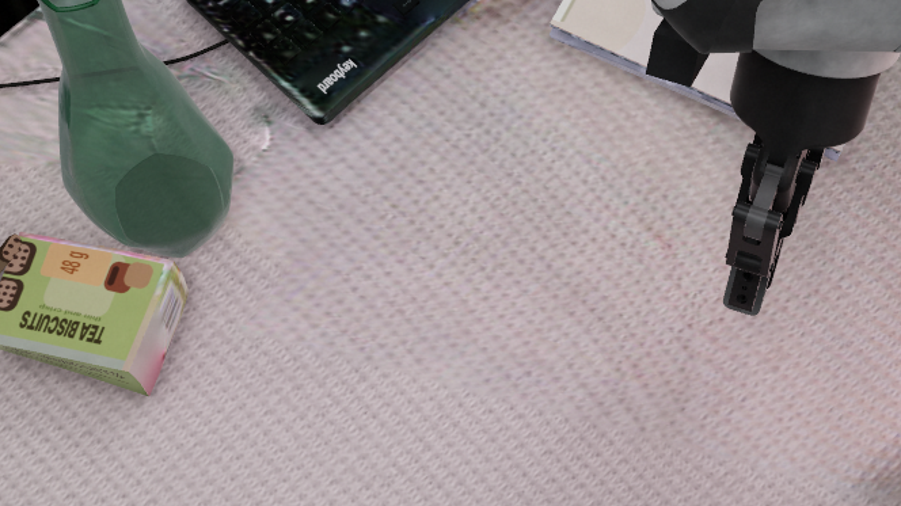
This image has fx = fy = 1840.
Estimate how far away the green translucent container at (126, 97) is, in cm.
110.1
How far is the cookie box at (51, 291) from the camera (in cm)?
113.3
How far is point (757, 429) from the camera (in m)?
1.13
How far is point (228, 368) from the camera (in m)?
1.16
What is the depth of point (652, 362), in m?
1.15
